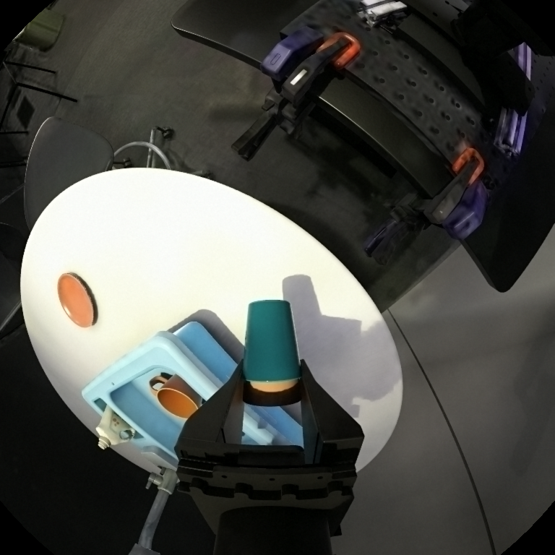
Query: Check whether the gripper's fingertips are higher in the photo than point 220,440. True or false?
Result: True
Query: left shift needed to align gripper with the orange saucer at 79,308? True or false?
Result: True
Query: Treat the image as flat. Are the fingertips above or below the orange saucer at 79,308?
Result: Below
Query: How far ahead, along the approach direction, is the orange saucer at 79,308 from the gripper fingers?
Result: Around 15.1 cm
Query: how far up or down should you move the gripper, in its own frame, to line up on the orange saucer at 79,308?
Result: 2.3 cm down
